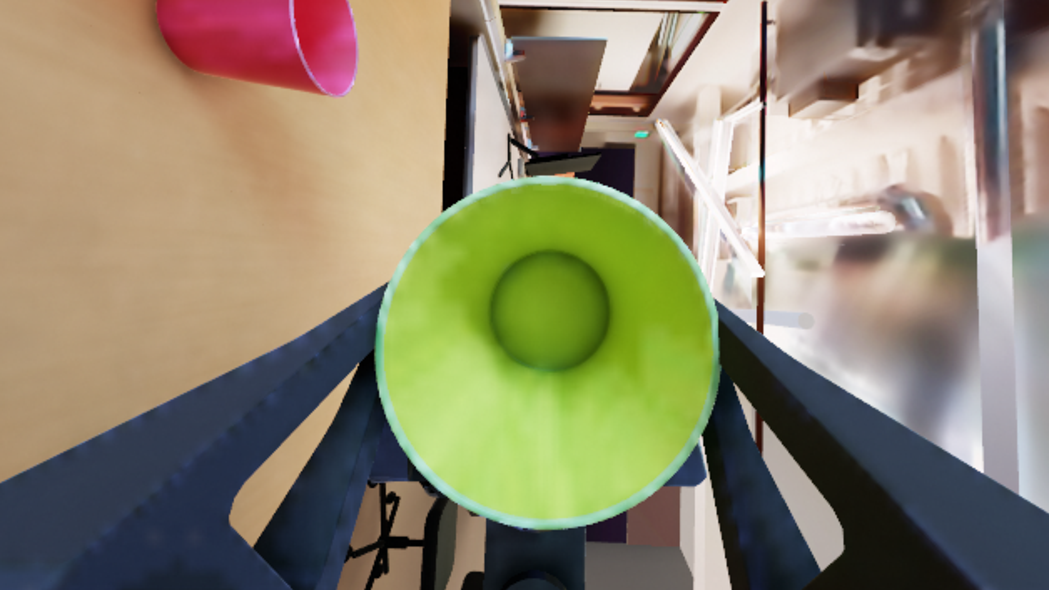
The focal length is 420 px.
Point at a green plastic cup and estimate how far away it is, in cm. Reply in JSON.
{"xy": [518, 408], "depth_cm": 13.7}
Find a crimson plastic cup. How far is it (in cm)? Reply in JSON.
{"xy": [253, 24], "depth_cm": 22.7}
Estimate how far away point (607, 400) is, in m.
0.133
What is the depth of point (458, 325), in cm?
13.9
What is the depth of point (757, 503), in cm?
8.6
